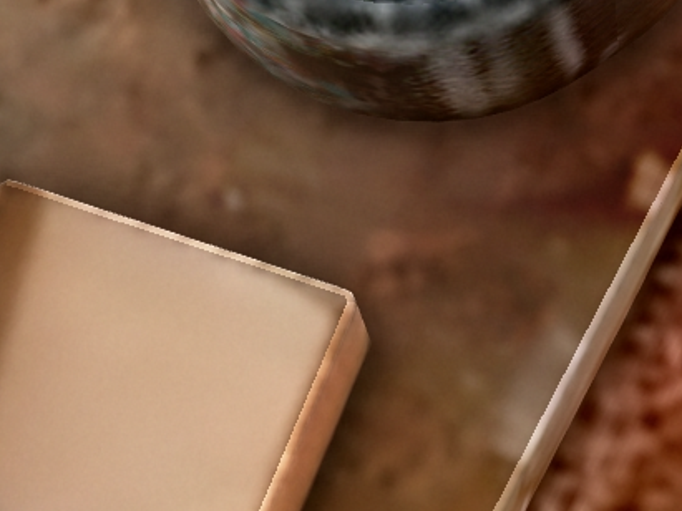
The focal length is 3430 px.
Quick one: depth of the spot at pixel (188, 425)? Tell me briefly. Answer: From the viewpoint of this photo, the spot at pixel (188, 425) is 483 millimetres away.
Quick one: depth of the wooden block near (125, 355)? Tell me briefly. Answer: From the viewpoint of this photo, the wooden block near (125, 355) is 487 millimetres away.
Quick one: depth of the spot at pixel (495, 58)? Tell me briefly. Answer: From the viewpoint of this photo, the spot at pixel (495, 58) is 494 millimetres away.
Quick one: depth of the spot at pixel (236, 389)? Tell me briefly. Answer: From the viewpoint of this photo, the spot at pixel (236, 389) is 484 millimetres away.
Quick one: depth of the spot at pixel (282, 73)? Tell me briefly. Answer: From the viewpoint of this photo, the spot at pixel (282, 73) is 516 millimetres away.
Quick one: depth of the spot at pixel (234, 374)? Tell me briefly. Answer: From the viewpoint of this photo, the spot at pixel (234, 374) is 484 millimetres away.
Depth of the spot at pixel (60, 206) from the viewer? Tell me briefly. Answer: From the lens, the spot at pixel (60, 206) is about 494 millimetres away.
